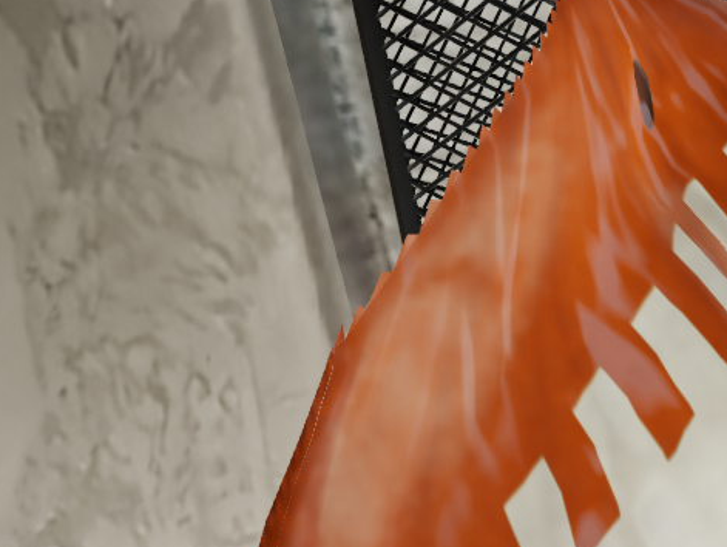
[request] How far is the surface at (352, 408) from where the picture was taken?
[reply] Roughly 2.2 in.
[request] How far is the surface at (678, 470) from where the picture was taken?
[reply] Roughly 3.5 in.
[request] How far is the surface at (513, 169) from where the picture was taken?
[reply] Roughly 3.1 in.
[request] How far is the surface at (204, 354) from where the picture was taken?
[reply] Roughly 16.4 in.
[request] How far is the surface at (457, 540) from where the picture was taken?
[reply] Roughly 2.8 in.
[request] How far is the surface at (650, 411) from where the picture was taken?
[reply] Roughly 3.5 in.
